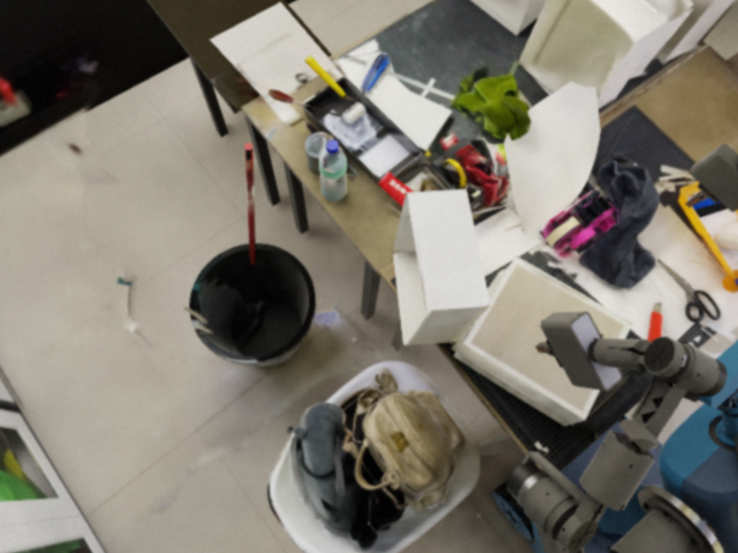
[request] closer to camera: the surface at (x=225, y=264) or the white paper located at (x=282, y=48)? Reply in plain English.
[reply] The nearer one is the white paper located at (x=282, y=48).
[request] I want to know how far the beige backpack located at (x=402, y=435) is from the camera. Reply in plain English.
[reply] Somewhere near 143 centimeters.
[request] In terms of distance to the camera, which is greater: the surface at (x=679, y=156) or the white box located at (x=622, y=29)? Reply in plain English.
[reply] The surface at (x=679, y=156) is further.
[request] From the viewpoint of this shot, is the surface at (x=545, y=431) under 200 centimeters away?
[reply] Yes
